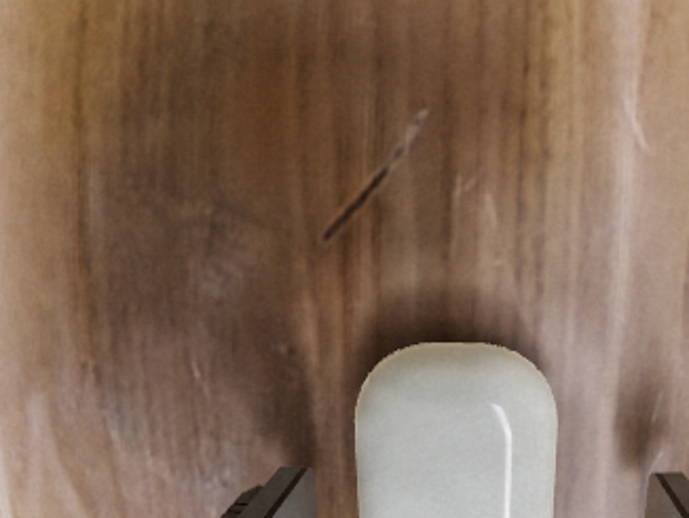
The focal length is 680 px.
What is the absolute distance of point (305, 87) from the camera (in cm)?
16.0

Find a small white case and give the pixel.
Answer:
[440,461]

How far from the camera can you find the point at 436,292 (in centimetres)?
15.7

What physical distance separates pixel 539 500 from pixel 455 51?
10.3 cm

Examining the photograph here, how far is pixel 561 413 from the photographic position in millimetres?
153

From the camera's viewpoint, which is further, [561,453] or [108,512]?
[108,512]

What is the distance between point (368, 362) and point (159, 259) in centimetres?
5.9

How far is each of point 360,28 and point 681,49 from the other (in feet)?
0.249

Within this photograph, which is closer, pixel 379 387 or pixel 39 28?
pixel 379 387

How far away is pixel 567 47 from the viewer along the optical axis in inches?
5.81

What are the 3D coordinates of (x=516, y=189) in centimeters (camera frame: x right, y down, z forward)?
(3.9, -1.6, 15.2)

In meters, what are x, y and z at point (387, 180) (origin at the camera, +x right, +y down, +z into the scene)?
(0.010, -0.018, 0.157)

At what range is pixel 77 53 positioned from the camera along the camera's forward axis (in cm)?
17.1

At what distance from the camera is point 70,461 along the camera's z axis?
18.0 cm

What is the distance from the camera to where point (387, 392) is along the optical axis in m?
0.140

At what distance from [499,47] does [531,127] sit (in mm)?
20

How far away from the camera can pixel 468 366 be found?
0.452 ft
